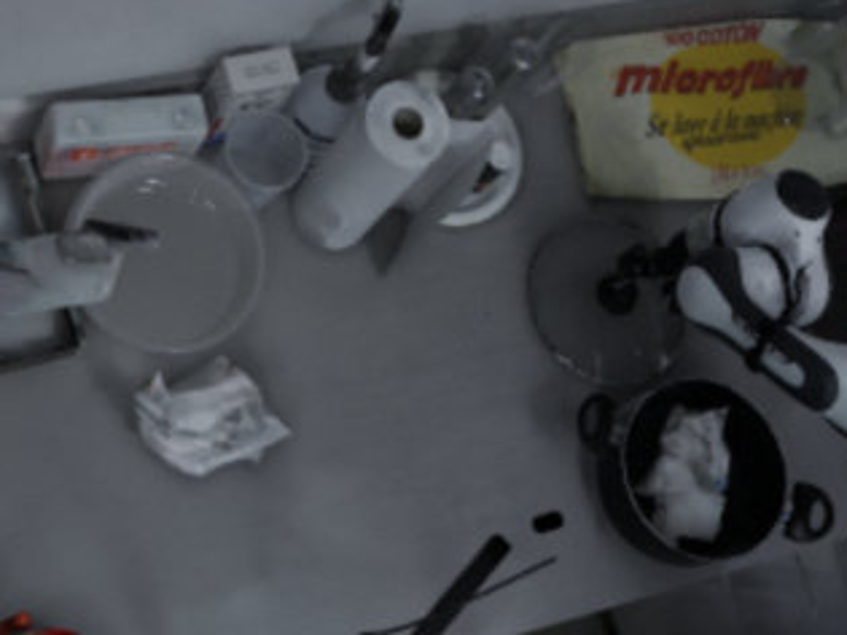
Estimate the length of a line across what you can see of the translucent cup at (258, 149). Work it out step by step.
Actual size ≈ 11.2 cm
Edge pixels: (233, 122), (292, 185)
Size in pixels = √((292 - 233)² + (185 - 122)²) = 86 px
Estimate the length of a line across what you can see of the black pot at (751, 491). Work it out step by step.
Actual size ≈ 26.2 cm
Edge pixels: (597, 491), (782, 450)
Size in pixels = √((782 - 597)² + (491 - 450)²) = 189 px
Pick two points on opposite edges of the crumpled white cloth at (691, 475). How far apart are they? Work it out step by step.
Actual size ≈ 10.8 cm
Edge pixels: (648, 473), (725, 477)
Size in pixels = √((725 - 648)² + (477 - 473)²) = 77 px
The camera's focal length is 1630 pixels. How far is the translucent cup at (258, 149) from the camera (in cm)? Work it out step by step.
Depth = focal length · actual size / size in pixels = 1630 · 11.2 / 86 = 212.3 cm
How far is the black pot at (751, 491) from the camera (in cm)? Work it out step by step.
Depth = focal length · actual size / size in pixels = 1630 · 26.2 / 189 = 226.0 cm
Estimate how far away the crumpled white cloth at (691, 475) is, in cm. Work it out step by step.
Depth = focal length · actual size / size in pixels = 1630 · 10.8 / 77 = 228.6 cm
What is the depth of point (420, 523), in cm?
212.7
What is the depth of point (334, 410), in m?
2.13
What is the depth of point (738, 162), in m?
2.39
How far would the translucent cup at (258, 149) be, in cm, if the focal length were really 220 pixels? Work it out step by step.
Depth = focal length · actual size / size in pixels = 220 · 11.2 / 86 = 28.7 cm
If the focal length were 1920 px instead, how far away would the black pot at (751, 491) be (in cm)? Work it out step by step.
Depth = focal length · actual size / size in pixels = 1920 · 26.2 / 189 = 266.2 cm
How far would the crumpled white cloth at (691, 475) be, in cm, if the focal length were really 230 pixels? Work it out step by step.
Depth = focal length · actual size / size in pixels = 230 · 10.8 / 77 = 32.3 cm
